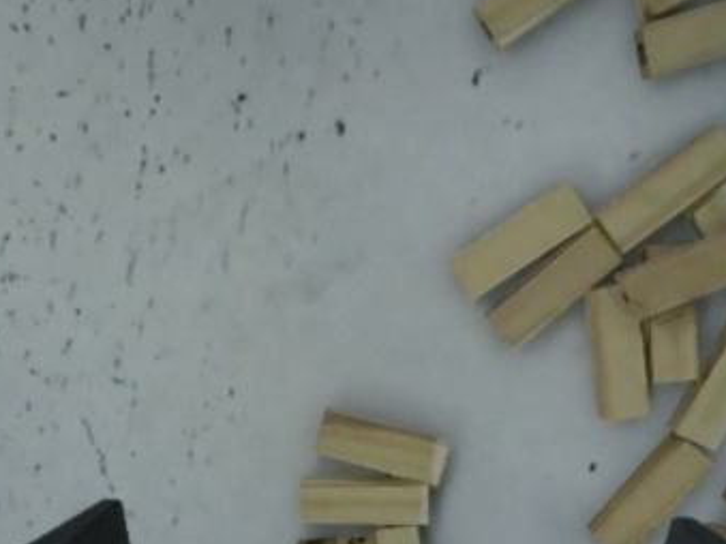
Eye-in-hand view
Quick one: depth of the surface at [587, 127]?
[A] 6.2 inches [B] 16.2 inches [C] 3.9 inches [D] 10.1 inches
[D]

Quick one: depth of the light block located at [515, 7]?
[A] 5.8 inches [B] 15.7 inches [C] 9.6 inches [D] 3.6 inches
[C]

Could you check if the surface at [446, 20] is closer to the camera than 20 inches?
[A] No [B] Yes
[B]

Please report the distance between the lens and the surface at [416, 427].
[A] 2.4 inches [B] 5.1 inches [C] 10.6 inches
[C]

